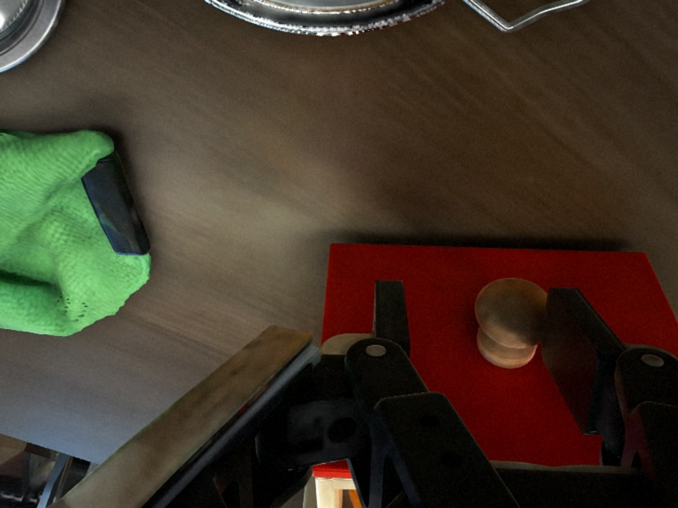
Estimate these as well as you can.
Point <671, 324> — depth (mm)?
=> 196 mm.
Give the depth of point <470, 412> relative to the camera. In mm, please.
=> 172 mm.
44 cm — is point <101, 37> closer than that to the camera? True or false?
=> True.
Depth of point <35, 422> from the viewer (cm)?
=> 35.4 cm.
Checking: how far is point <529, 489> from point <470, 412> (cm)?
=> 8.4 cm.
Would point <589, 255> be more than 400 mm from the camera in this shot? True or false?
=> False.
